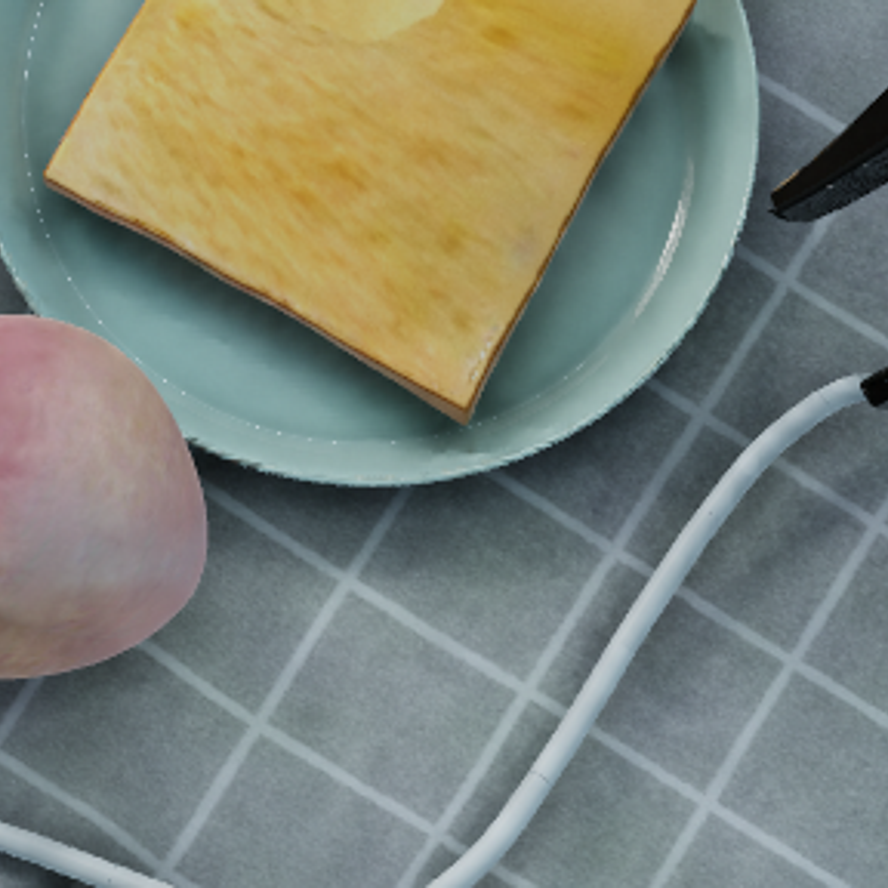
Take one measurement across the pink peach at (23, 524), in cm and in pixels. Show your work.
Real span ≈ 7.8 cm
Opposite edges: (23, 314), (23, 677)
Span in the image = 677 - 314 = 363 px
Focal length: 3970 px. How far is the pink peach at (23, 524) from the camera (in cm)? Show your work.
Distance = focal length · real span / span in the image = 3970 · 7.8 / 363 = 85.3 cm
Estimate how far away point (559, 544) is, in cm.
91.3
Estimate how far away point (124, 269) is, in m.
0.918
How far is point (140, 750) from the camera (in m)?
0.894
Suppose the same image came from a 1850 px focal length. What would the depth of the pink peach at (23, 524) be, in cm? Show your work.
Distance = focal length · real span / span in the image = 1850 · 7.8 / 363 = 39.8 cm
